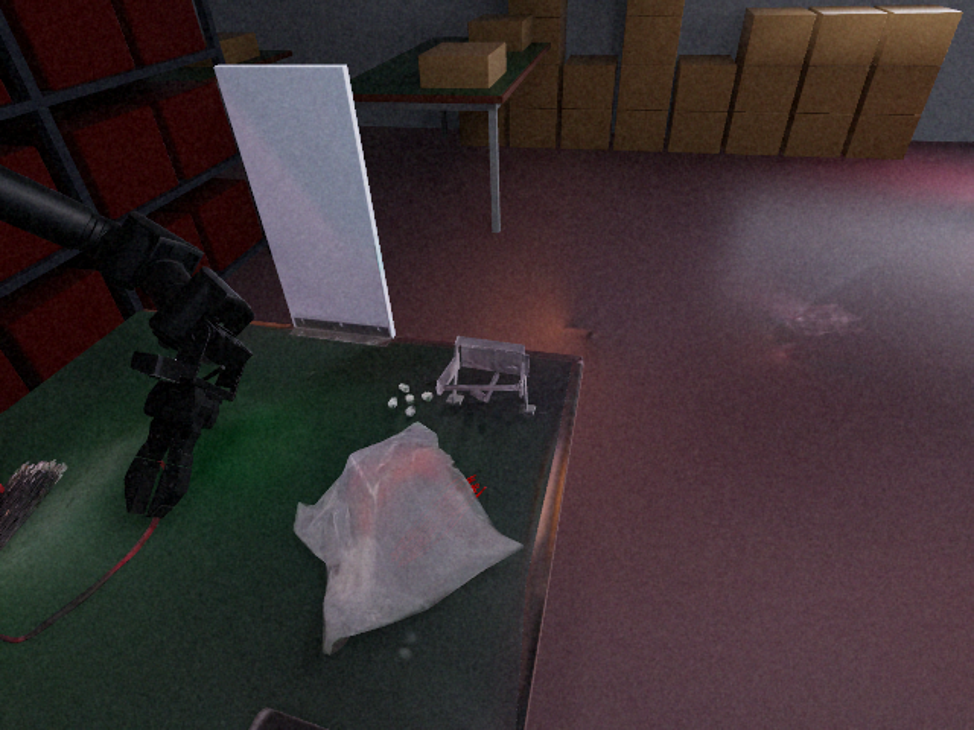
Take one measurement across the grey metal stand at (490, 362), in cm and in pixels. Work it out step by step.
Actual size ≈ 10.1 cm
Opposite edges: (485, 401), (493, 340)
Size in the image = sqrt((493 - 485)^2 + (401 - 340)^2) = 62 px
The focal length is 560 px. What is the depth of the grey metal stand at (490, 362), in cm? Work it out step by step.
Distance from the camera = focal length * actual size / size in the image = 560 * 10.1 / 62 = 91.2 cm
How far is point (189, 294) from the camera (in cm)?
86.4
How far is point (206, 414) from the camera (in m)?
0.820
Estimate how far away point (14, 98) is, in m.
1.845
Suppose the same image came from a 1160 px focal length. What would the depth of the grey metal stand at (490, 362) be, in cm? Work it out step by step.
Distance from the camera = focal length * actual size / size in the image = 1160 * 10.1 / 62 = 189.0 cm
